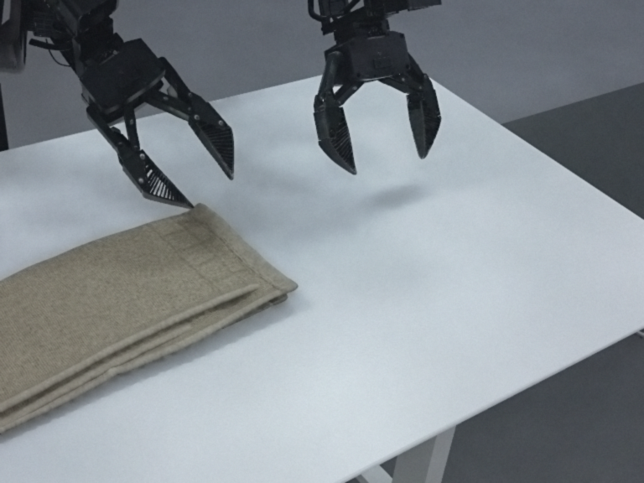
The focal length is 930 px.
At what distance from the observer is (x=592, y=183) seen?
2.658 meters

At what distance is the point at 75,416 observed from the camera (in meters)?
0.788

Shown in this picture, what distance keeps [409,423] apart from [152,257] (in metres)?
0.311

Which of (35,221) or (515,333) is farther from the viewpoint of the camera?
(35,221)

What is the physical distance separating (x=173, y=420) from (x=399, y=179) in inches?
18.17

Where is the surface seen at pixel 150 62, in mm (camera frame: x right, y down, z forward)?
(-172, -180, 934)

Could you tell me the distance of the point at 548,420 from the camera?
1911 millimetres

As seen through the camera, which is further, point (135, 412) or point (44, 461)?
point (135, 412)

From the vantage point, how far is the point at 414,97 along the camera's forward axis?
109.1 centimetres

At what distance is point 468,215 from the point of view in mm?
1083

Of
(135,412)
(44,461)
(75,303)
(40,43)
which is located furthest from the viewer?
(40,43)

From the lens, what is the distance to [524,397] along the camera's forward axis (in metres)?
1.955

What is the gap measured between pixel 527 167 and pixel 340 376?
1.513 feet

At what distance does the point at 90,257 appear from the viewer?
925 mm

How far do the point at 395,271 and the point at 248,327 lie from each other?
0.181 m

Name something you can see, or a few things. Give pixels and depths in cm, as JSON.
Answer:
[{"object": "tan towel", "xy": [173, 270], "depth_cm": 92.5}]

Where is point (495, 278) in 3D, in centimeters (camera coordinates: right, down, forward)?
(18.5, 4.0, 99.2)

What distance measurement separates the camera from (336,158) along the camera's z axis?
1.037m
